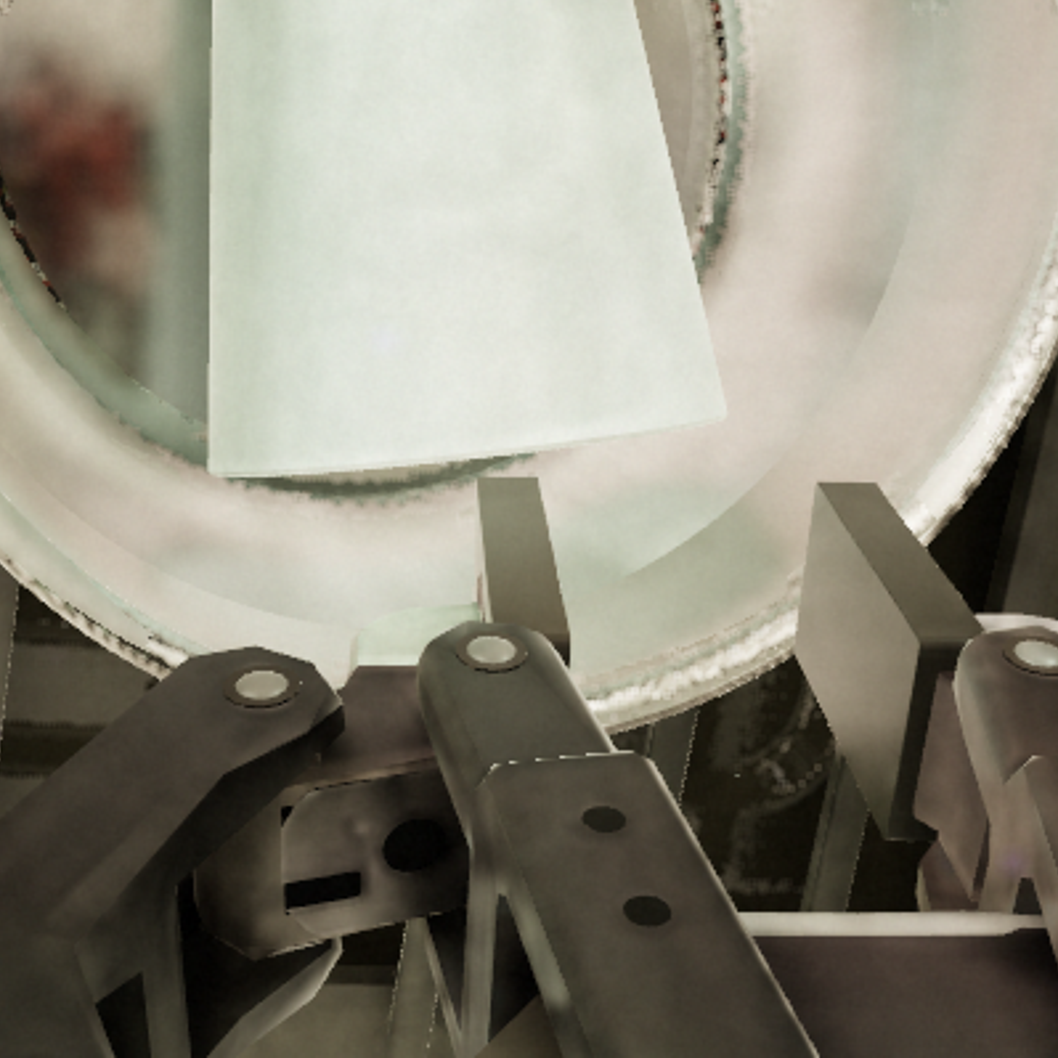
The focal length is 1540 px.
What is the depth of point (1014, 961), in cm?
9.6
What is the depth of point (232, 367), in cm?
24.2
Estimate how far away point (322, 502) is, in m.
0.306
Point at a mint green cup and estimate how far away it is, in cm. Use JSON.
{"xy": [404, 224], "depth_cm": 22.3}
